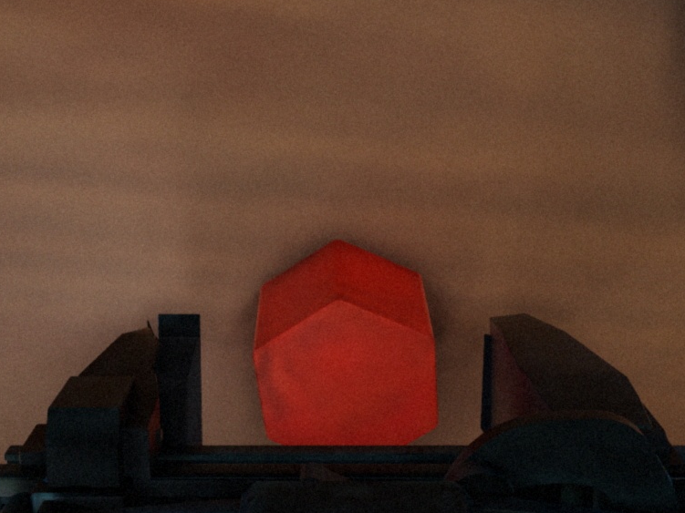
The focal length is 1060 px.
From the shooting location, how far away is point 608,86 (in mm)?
188

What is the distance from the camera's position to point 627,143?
193mm

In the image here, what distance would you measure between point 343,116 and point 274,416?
0.180ft

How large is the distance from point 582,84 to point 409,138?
1.26 inches

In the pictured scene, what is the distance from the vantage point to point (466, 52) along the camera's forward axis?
0.608 ft

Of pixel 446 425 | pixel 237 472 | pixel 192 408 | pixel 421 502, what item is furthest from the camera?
pixel 446 425

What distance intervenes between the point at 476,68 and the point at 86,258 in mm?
81

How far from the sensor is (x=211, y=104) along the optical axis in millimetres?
188

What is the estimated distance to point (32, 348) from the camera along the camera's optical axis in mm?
207

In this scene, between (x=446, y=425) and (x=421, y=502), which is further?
(x=446, y=425)

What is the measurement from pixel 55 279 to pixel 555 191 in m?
0.096

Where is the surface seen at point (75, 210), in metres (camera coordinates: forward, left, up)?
(0.196, 0.050, 0.009)

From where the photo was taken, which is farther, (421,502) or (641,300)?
(641,300)

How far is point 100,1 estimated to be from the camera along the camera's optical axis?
0.181 metres

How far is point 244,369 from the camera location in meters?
0.210

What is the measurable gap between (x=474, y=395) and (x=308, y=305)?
5.1cm

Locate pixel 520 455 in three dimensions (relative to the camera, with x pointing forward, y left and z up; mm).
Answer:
(136, -23, -25)

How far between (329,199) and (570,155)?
0.045m

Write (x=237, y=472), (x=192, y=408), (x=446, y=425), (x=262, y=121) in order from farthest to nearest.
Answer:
(x=446, y=425) > (x=262, y=121) > (x=192, y=408) > (x=237, y=472)

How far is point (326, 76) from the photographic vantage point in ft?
0.612

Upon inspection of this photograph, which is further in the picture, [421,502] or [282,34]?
[282,34]

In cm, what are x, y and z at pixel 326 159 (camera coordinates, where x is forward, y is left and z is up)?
(19.3, 0.3, 1.8)

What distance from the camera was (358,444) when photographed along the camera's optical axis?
7.33 inches
